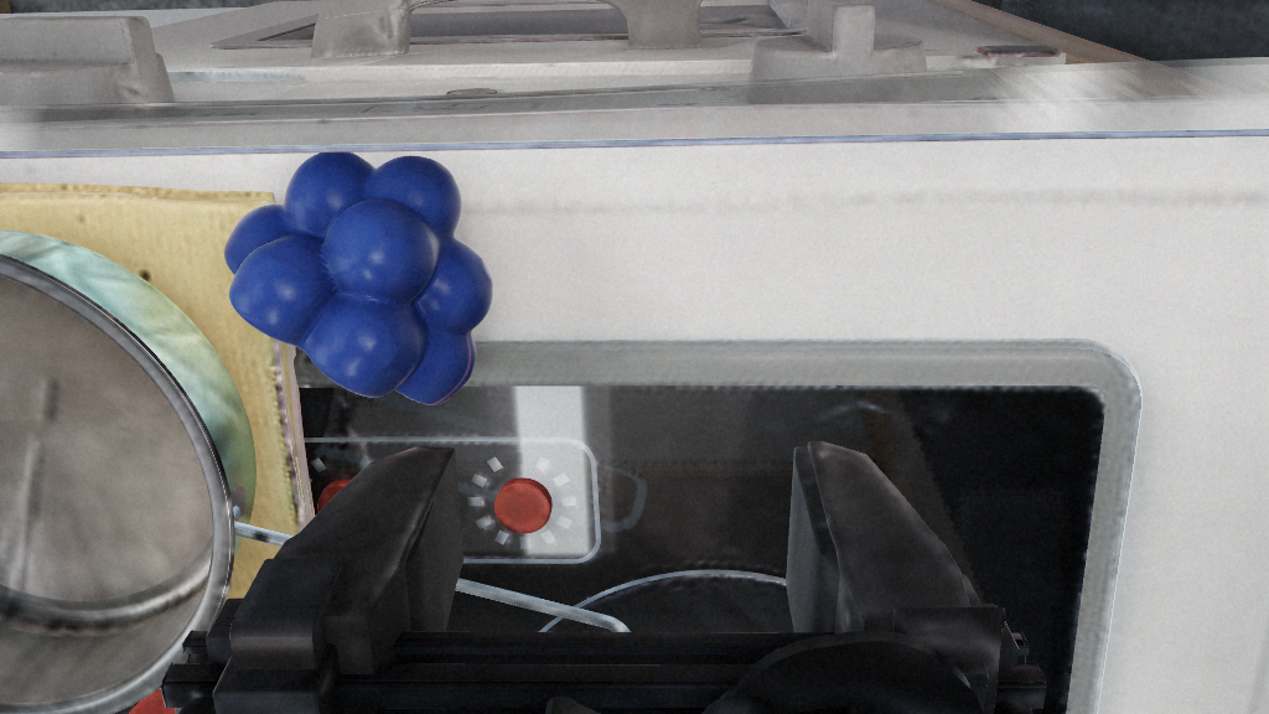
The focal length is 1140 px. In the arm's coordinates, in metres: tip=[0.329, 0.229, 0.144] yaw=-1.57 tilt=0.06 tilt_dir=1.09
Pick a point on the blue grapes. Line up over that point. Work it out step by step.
Blue grapes: pixel (309, 279)
Spot straight below the gripper: (631, 371)
Offset right in the picture ~ -0.049 m
Offset up in the picture ~ 0.030 m
Picture right, in the arm's axes = (cos(yaw), sin(yaw)) = (cos(-1.57), sin(-1.57)) = (0.001, -1.000)
Picture up, in the arm's axes = (-sin(yaw), cos(yaw)) = (1.000, 0.001)
Move = offset right * picture right + offset up * picture up = -0.049 * (0.001, -1.000) + 0.030 * (1.000, 0.001) = (0.030, 0.049) m
Target = tip + move = (0.329, 0.229) + (0.030, 0.049) = (0.359, 0.278) m
Length of the move = sqrt(0.030**2 + 0.049**2) = 0.057 m
Already lined up (within 0.02 m)? 0.057 >= 0.02, so no
